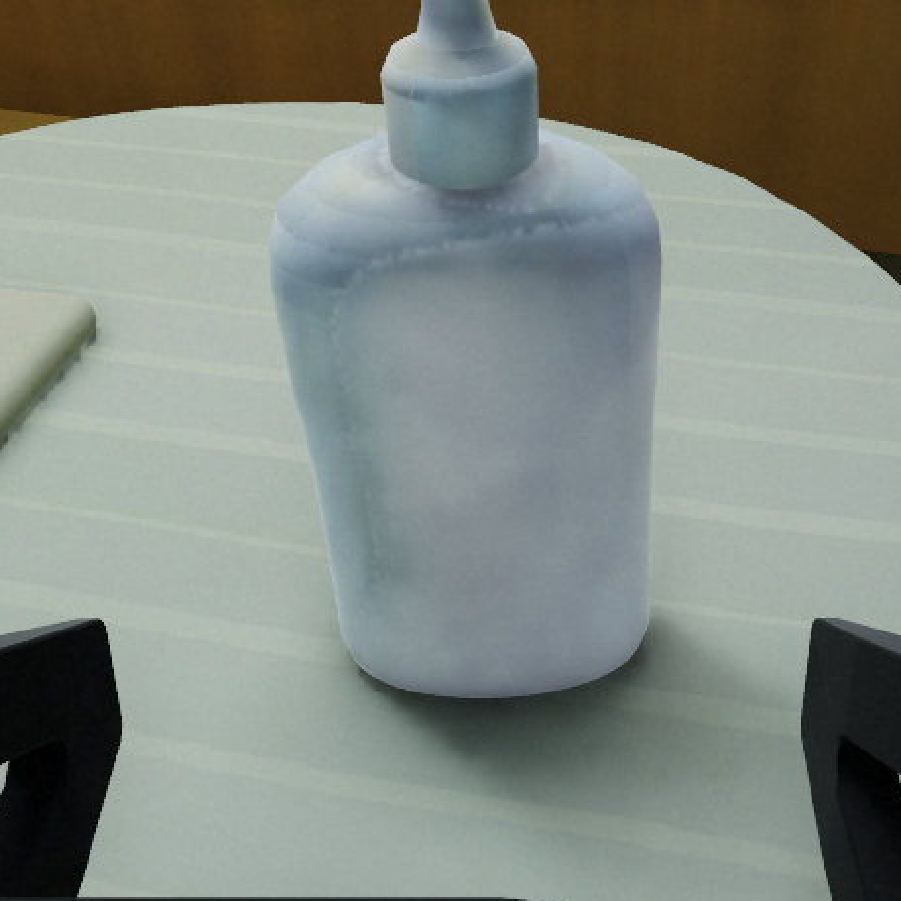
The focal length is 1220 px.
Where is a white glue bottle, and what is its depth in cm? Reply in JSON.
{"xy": [530, 339], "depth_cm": 13.5}
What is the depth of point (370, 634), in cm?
17.0
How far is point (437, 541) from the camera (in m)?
0.15
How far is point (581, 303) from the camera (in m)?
0.13
